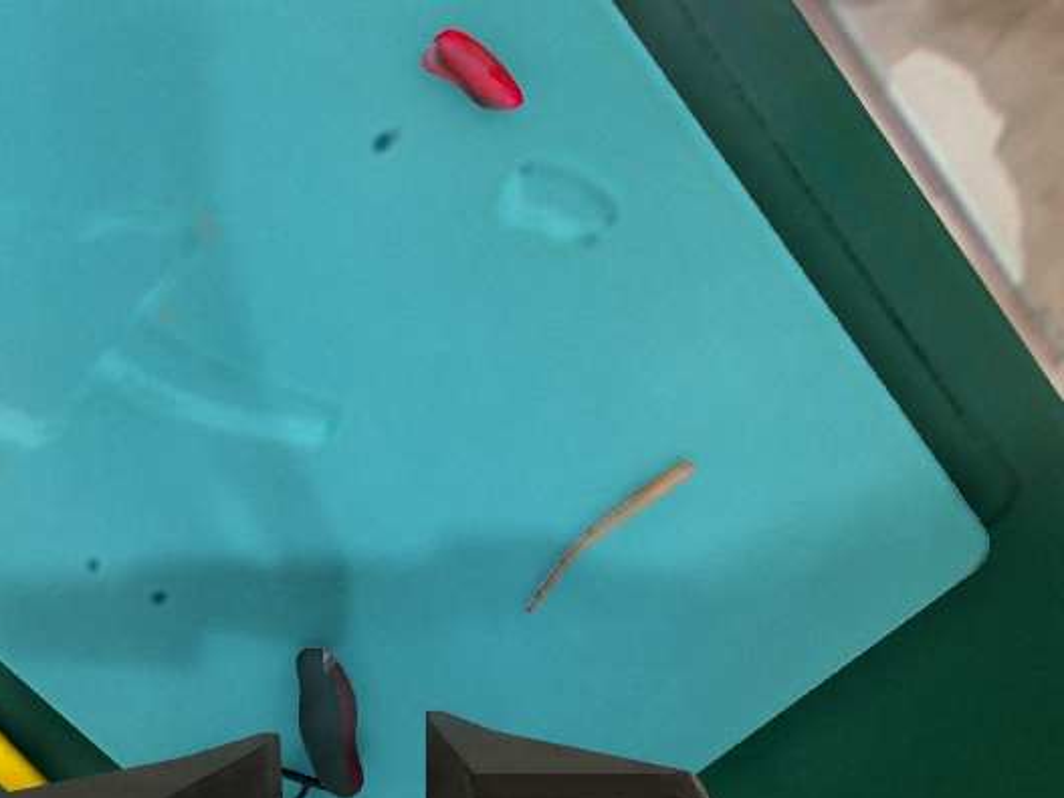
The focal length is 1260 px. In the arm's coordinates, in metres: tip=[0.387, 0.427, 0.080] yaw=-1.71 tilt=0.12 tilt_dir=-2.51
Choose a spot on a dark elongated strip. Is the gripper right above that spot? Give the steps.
Dark elongated strip: pixel (326, 714)
Spot straight below the gripper: (348, 679)
Offset right in the picture ≈ -0.003 m
Offset up in the picture ≈ -0.006 m
Picture right, in the arm's axes = (cos(yaw), sin(yaw)) = (cos(-1.71), sin(-1.71)) = (-0.139, -0.990)
Picture up, in the arm's axes = (-sin(yaw), cos(yaw)) = (0.990, -0.139)
Move = offset right * picture right + offset up * picture up = -0.003 * (-0.139, -0.990) + (-0.006) * (0.990, -0.139) = (-0.006, 0.004) m
Target = tip + move = (0.387, 0.427) + (-0.006, 0.004) = (0.381, 0.431) m
Distance to move = sqrt((-0.006)^2 + 0.004^2) = 0.007 m
Lined up (within 0.02 m)? 0.007 < 0.02, so yes
